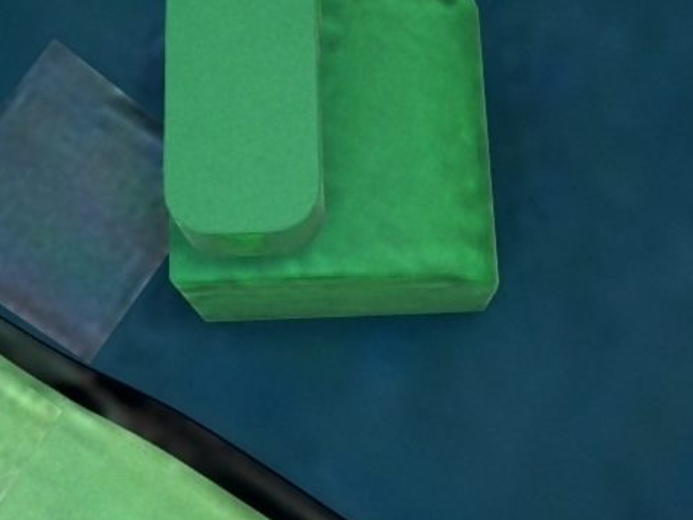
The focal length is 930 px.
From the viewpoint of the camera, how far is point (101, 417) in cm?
19.8

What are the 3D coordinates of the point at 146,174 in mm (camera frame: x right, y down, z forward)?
(-46, -19, 215)

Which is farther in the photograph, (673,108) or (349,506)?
(673,108)

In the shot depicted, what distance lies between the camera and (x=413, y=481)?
0.643 feet

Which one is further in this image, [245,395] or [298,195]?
[245,395]

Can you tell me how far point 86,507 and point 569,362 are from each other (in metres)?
0.107

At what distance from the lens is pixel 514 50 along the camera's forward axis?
0.726ft

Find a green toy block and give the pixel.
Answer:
(266, 48)

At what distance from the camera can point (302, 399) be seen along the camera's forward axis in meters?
0.201

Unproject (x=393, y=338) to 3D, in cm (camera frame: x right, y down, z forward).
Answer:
(1.0, 1.7, 20.4)

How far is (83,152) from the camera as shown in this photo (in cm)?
21.6

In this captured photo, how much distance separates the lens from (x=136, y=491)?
19.4 centimetres

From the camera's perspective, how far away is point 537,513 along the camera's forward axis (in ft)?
0.636

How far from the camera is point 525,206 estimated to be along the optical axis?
0.693 ft

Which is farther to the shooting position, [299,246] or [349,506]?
[349,506]

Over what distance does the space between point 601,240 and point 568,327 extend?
2.2 cm

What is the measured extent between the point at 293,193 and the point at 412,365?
0.062m

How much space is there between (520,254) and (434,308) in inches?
0.99
